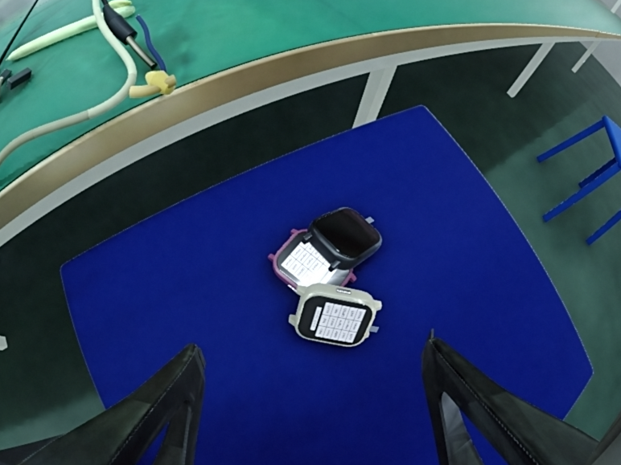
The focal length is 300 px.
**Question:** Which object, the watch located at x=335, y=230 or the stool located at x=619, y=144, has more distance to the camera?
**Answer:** I'd go with the stool.

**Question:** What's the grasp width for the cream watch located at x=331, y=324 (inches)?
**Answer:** Just about 1.9 in.

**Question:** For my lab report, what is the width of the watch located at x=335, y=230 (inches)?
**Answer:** 1.6 in or so.

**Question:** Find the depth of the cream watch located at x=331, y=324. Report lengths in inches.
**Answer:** Roughly 7.0 in.

